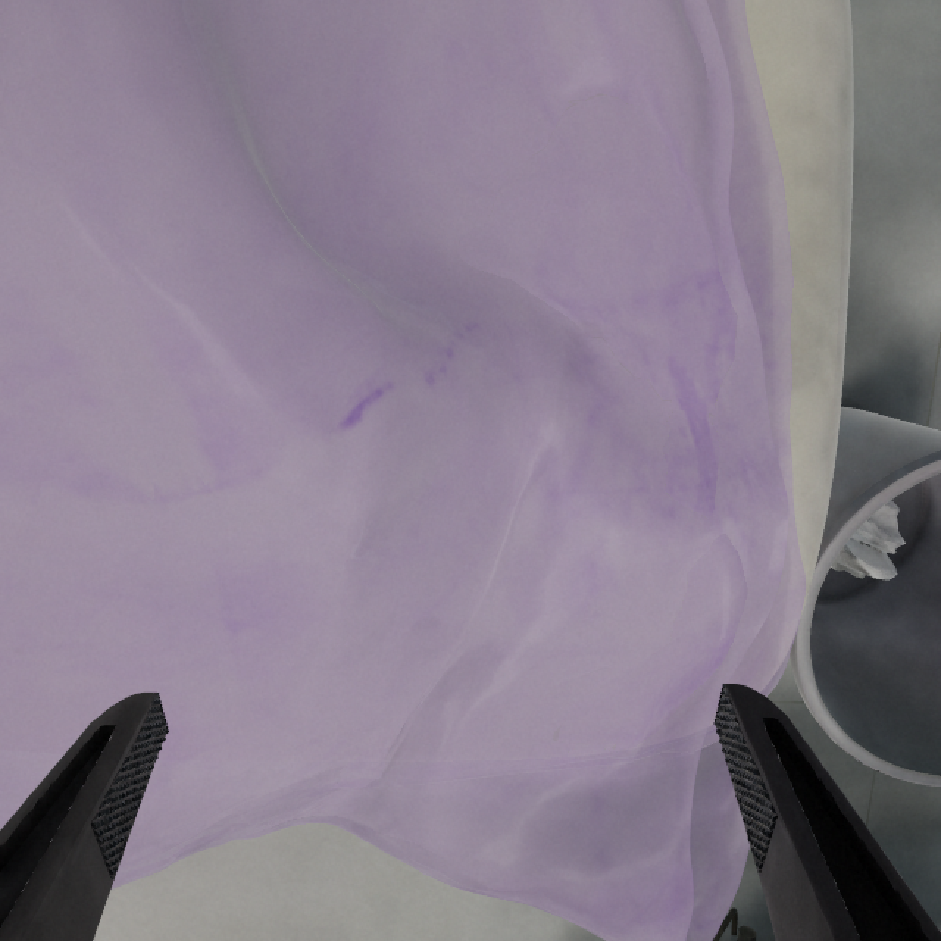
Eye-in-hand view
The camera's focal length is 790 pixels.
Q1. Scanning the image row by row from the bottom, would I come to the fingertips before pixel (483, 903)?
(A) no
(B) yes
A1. A

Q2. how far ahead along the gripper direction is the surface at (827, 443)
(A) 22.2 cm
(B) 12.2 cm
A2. B

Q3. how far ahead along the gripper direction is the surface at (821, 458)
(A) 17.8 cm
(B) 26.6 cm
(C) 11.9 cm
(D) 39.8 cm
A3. C

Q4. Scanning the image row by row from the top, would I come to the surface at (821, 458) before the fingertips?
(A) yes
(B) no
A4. A

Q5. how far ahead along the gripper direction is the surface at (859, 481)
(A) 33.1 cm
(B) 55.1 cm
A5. A

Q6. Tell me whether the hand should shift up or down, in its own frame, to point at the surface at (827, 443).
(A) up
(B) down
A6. B

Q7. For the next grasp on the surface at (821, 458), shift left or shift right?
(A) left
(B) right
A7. B

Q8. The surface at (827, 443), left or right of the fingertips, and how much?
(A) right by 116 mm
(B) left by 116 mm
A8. A

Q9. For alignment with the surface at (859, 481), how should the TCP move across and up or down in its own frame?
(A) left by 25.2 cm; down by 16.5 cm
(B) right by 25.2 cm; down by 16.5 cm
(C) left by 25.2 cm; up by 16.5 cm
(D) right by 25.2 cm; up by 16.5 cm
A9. B

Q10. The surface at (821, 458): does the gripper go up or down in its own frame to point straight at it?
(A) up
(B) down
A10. B

